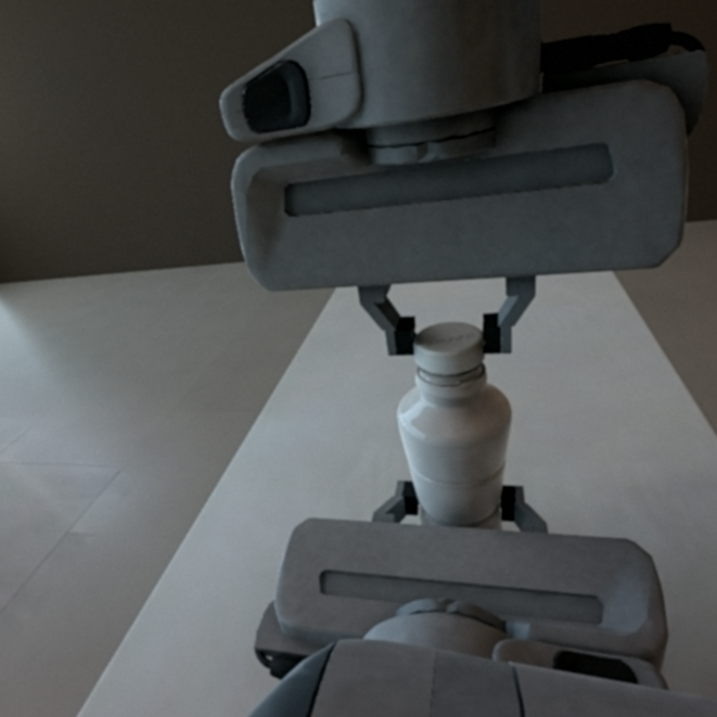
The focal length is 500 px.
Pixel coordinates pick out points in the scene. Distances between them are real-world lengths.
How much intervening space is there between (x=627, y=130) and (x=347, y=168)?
0.111 meters

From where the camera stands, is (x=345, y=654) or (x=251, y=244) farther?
(x=251, y=244)

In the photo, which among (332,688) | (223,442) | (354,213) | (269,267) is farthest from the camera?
(223,442)

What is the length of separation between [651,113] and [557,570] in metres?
0.212

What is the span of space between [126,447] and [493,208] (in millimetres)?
1854

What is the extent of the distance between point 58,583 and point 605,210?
1548 mm

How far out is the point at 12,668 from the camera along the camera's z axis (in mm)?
1097

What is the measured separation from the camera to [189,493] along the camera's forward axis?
1.531m

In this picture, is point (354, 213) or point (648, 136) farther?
point (354, 213)

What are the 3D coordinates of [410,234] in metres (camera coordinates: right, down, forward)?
(0.024, -0.057, 0.236)

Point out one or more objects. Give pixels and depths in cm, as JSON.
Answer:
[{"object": "white bottle cap", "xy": [431, 353], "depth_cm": 26.7}]

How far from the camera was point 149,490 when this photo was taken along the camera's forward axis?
5.139 ft

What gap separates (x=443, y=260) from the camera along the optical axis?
0.781 feet

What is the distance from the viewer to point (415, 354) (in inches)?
10.98

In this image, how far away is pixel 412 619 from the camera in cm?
22.3

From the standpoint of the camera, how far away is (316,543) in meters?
0.297

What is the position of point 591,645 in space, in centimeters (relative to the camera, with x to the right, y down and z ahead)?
(10.0, 12.3, 21.8)

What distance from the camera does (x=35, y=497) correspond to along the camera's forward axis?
63.66 inches
